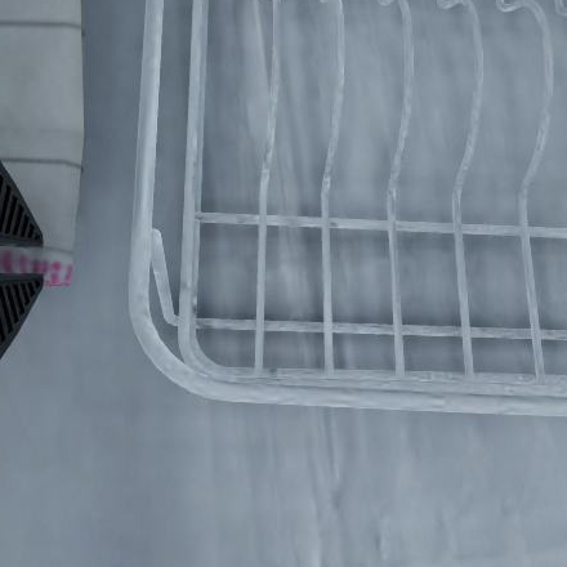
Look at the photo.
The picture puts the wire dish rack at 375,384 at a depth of 21.2 centimetres.
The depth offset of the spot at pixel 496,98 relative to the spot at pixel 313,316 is 4.7 centimetres.
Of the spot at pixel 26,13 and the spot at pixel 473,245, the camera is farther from the spot at pixel 473,245.
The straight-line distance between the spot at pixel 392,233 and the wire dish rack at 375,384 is 7.1 centimetres.
